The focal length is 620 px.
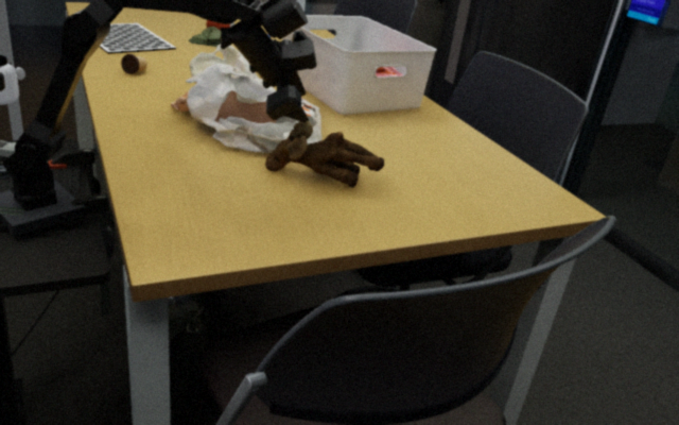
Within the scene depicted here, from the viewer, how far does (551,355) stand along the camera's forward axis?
2.415 meters

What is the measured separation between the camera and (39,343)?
2.142 m

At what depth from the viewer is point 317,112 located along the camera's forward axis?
4.962ft

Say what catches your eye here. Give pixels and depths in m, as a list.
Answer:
- brown stuffed toy (315, 159): 1.199 m

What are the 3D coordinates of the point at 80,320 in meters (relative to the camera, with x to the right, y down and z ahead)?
(-0.956, 0.397, 2.270)

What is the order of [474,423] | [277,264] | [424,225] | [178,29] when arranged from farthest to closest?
1. [178,29]
2. [424,225]
3. [474,423]
4. [277,264]

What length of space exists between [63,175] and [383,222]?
769 mm

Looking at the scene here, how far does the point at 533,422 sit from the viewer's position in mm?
2096

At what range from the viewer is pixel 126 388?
2.014m

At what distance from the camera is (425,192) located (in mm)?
1242

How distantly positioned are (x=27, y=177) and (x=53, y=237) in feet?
0.408

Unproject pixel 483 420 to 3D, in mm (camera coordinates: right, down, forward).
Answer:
(240, 346, 1029)

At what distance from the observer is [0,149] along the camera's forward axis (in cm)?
138.9

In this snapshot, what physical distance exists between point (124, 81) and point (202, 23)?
730 millimetres

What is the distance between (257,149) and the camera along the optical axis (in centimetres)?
130.7

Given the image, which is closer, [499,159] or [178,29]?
[499,159]

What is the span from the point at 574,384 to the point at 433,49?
1398mm

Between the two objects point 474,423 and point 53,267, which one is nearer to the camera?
point 474,423
